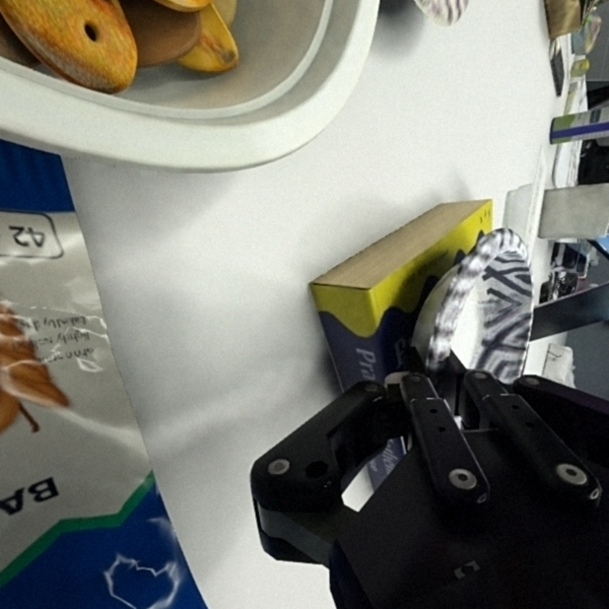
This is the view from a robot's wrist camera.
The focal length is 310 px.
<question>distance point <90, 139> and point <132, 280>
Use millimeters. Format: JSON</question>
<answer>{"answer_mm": 70}</answer>
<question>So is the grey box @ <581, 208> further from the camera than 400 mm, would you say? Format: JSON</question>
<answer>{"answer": true}</answer>
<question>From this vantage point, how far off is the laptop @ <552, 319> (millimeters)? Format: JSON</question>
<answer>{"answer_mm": 528}</answer>
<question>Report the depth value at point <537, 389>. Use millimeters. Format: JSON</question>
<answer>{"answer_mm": 93}</answer>
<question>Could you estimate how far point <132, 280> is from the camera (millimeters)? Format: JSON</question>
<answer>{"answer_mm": 124}</answer>
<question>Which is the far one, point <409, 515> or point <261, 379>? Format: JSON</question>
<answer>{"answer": "point <261, 379>"}</answer>
